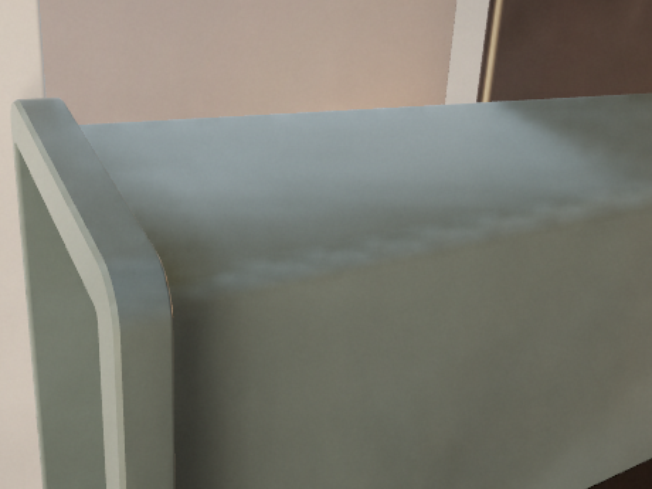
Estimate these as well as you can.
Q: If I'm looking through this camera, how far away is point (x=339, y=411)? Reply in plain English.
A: It's 0.139 metres away.
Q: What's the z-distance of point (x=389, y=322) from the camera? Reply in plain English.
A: 0.137 metres from the camera.
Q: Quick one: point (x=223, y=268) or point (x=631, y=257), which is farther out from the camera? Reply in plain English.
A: Point (x=631, y=257), it's more distant.
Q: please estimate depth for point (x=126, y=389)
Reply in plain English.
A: Around 0.111 metres.
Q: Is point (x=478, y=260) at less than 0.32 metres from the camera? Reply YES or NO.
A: YES.
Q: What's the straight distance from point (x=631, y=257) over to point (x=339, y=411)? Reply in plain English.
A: Around 0.053 metres, point to point.
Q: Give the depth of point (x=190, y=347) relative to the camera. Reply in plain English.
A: About 0.121 metres.
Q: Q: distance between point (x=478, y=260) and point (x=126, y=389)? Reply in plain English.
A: My estimate is 0.052 metres.
